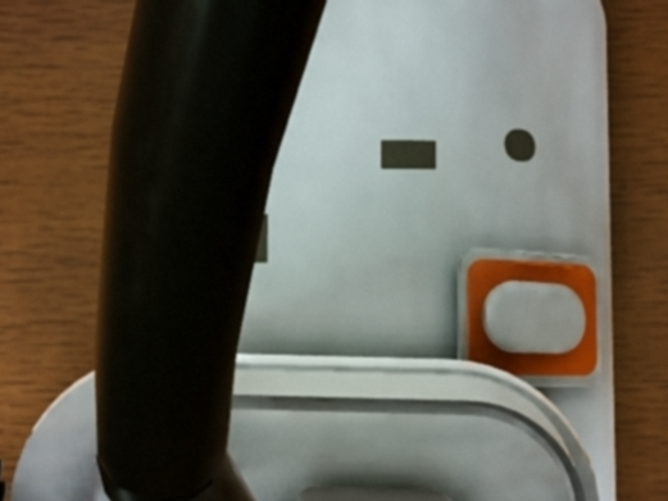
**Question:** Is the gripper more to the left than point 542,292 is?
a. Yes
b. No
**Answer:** a

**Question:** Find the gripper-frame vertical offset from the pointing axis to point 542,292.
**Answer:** up by 0.4in

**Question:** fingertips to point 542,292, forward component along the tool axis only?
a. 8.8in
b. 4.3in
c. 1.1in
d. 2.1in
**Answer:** c

